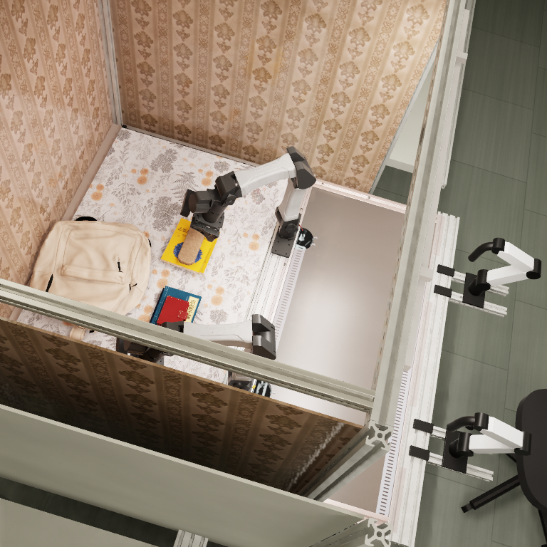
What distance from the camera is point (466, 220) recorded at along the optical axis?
343.4 cm

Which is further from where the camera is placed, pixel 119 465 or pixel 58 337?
pixel 119 465

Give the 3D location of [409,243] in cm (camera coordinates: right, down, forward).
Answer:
(25.3, -5.6, 116.1)

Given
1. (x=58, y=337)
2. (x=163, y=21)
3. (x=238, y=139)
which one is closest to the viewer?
(x=58, y=337)

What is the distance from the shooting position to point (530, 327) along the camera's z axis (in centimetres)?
316.5

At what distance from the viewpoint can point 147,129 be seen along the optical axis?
8.285 feet

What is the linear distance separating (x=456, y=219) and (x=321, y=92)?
78.2 cm

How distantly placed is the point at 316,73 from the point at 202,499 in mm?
1396

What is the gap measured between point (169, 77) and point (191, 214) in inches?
19.47

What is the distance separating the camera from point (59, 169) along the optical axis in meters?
2.11

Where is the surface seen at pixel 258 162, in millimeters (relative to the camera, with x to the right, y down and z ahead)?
(-61, -448, 2514)

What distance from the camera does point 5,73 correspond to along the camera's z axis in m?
1.59

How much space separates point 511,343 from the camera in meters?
3.11

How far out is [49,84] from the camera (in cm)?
184.8

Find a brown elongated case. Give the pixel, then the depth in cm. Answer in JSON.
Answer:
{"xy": [196, 238], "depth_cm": 221.1}

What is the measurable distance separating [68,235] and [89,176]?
32.5 cm

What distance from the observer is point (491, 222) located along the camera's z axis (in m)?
3.45

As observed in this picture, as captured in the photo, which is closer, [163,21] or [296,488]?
[296,488]
